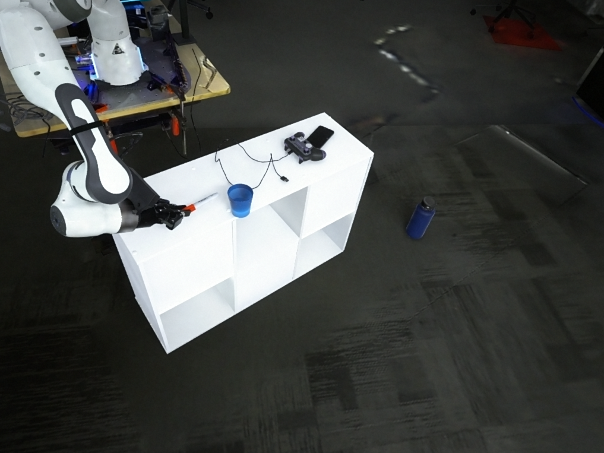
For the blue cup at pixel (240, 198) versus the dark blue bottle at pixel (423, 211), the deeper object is the dark blue bottle.
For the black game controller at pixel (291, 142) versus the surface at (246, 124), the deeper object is the surface at (246, 124).
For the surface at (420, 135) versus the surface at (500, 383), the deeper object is the surface at (420, 135).
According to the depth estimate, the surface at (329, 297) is 1.81m from the camera.
